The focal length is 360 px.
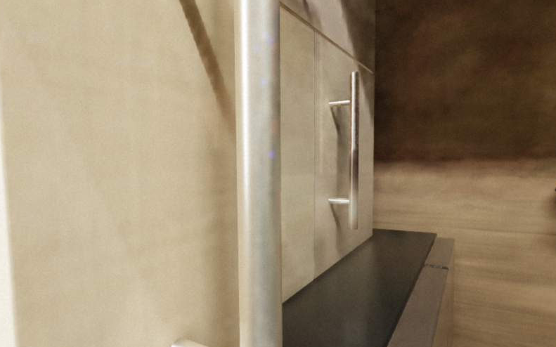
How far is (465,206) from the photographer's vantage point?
2.583 feet

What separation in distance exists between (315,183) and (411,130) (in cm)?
42.7

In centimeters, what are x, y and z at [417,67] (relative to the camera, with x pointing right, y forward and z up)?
(27.2, 81.4, 21.3)

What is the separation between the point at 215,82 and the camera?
5.32 inches

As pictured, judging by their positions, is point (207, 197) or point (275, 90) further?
point (207, 197)

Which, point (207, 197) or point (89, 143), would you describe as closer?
point (89, 143)

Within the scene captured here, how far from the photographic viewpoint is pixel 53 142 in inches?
3.05

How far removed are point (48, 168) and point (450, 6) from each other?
2.833 ft

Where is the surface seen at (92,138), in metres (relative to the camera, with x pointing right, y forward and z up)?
(-0.048, 0.087, 0.009)

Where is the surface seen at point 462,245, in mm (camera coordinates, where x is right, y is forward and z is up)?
(355, 792, -146)

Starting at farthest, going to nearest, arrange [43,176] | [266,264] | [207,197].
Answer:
[207,197] → [266,264] → [43,176]

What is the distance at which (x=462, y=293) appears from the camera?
2.608 feet

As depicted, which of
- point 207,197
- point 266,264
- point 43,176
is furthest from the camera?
point 207,197

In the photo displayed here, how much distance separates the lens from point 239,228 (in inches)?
3.86

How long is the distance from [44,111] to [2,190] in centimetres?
2.0

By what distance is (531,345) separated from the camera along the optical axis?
0.75 metres

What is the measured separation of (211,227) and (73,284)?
58 mm

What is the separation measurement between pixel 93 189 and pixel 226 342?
89 mm

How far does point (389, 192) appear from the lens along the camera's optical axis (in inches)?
33.25

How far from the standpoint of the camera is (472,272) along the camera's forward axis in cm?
78.6

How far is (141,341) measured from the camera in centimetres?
10.2

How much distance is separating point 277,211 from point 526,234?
795 mm
